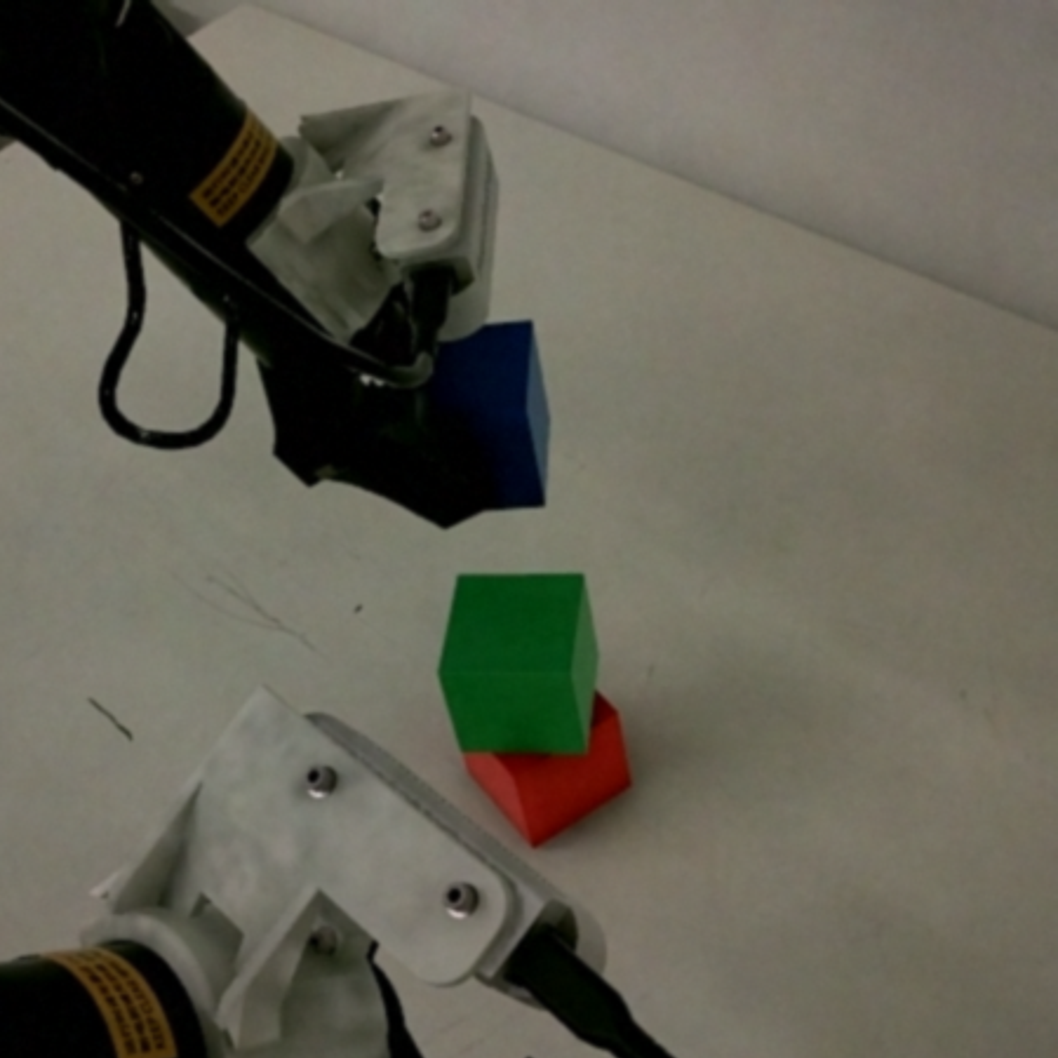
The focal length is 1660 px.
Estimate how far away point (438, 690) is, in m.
0.739
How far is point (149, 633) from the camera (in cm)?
79.7
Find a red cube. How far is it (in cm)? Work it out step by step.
Location: (518, 788)
Endpoints: (494, 803), (622, 741)
Size in the image = sqrt((622 - 494)^2 + (803 - 741)^2) = 142 px
Real size ≈ 6.0 cm
Distance from the camera = focal length * real size / size in the image = 1660 * 6.0 / 142 = 70.1 cm
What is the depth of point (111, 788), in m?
0.736
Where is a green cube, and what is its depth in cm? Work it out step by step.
Location: (527, 650)
Endpoints: (518, 573), (518, 751)
Size in the image = 751 - 573 = 178 px
Real size ≈ 6.9 cm
Distance from the camera = focal length * real size / size in the image = 1660 * 6.9 / 178 = 64.3 cm
